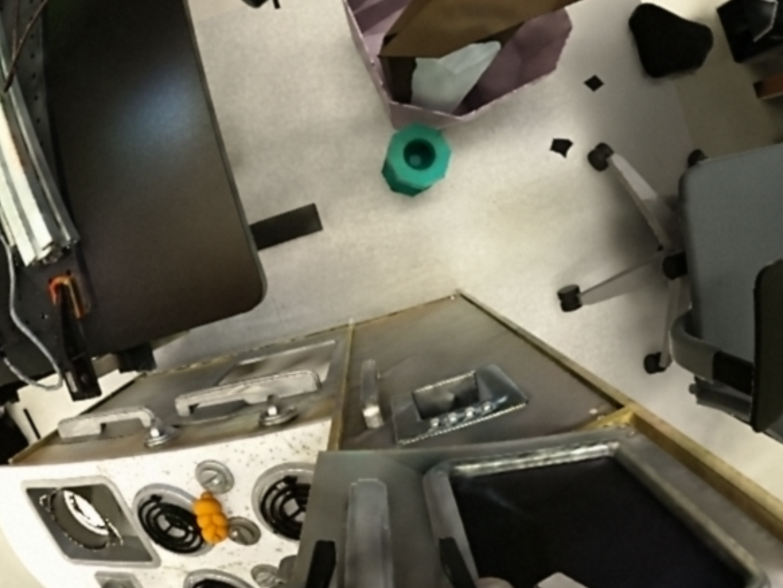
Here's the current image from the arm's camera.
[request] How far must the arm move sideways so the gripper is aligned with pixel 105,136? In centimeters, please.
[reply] 23.6 cm left
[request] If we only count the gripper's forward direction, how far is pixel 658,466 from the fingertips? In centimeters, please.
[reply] roughly 8.5 cm
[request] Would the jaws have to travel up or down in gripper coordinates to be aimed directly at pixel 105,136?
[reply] up
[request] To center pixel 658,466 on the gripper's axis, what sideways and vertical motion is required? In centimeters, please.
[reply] 18.6 cm right; 1.8 cm down
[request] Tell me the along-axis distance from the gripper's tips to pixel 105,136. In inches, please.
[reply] roughly 6.1 in
